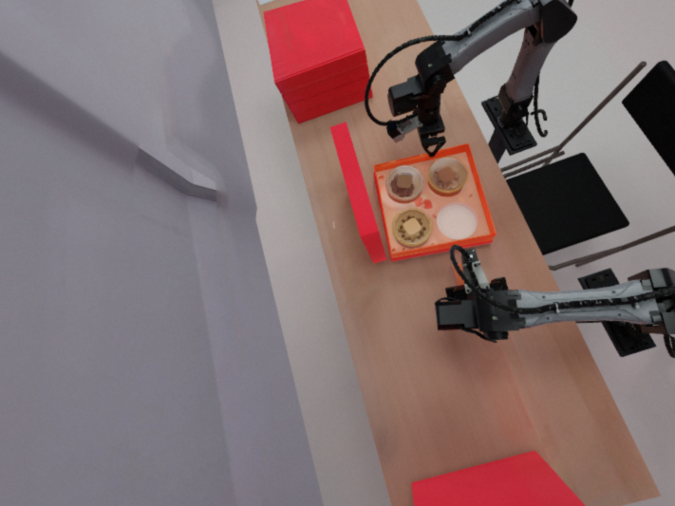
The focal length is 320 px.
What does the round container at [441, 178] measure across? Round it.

0.11 meters

